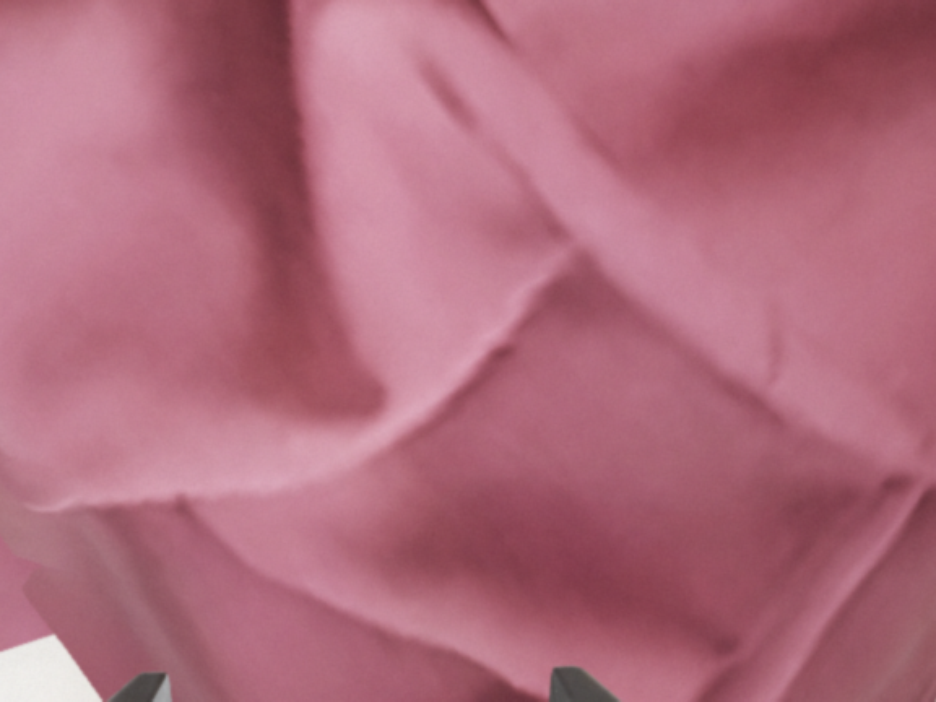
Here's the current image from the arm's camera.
how far in front of the tool tip is the point at (x=836, y=283), along the approach
Measure in centimetres. Return JSON. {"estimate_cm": 5.1}
Calculate the end-effector-frame translation, excluding approach, that aligns the gripper with the point at (x=836, y=283). Measure in centimetres. Return JSON. Use signs: + is left and up. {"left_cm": -6.4, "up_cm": 2.9}
